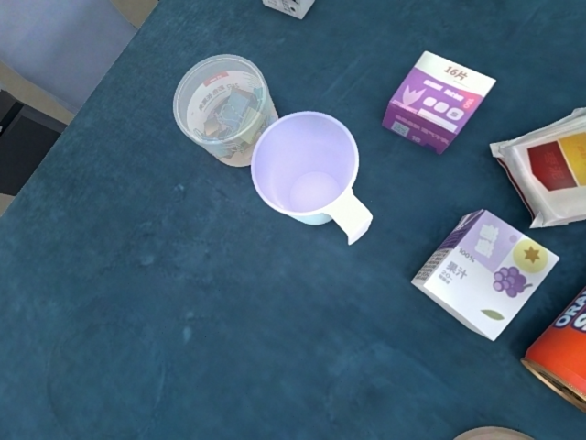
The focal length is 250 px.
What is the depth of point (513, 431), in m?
0.21
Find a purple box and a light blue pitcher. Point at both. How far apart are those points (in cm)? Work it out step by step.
Purple box: pixel (432, 101), depth ~ 23.4 cm
Light blue pitcher: pixel (287, 168), depth ~ 25.3 cm
Gap across the image ~ 14.9 cm
Depth gap = 25.3 - 23.4 = 1.9 cm
Total distance = sqrt(gap across the image**2 + depth gap**2) = sqrt(14.9**2 + 1.9**2) = 15.0 cm
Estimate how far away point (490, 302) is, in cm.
20.1
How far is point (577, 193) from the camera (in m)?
0.21
